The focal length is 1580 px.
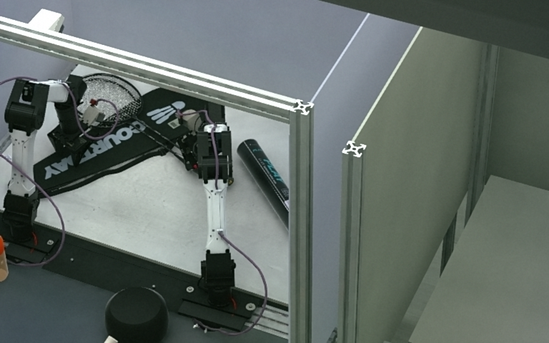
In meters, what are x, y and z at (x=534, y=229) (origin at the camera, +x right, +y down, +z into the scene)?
(0.730, 0.164, 4.430)

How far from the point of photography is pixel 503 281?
4283mm

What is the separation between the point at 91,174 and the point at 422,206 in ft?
3.42

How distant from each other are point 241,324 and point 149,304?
25.4 cm

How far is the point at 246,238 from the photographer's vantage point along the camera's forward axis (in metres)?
4.42

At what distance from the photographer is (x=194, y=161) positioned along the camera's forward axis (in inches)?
179.33

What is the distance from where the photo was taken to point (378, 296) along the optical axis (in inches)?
154.83

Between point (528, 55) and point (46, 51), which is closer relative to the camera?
point (46, 51)

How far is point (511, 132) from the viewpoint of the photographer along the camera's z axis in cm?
449.8

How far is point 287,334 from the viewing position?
415.7 cm

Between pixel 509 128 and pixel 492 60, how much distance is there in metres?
0.27

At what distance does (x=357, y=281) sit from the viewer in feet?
11.58

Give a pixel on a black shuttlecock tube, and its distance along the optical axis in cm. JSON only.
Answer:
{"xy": [271, 187], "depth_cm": 447.6}

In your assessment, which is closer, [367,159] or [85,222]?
[367,159]

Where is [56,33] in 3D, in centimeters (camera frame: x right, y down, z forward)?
(-48.3, -30.4, 348.5)

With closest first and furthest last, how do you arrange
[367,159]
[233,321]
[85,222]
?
1. [367,159]
2. [233,321]
3. [85,222]

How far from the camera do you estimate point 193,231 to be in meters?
4.44

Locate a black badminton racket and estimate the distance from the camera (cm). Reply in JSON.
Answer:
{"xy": [115, 76], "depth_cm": 491.1}

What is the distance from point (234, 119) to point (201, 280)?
665mm
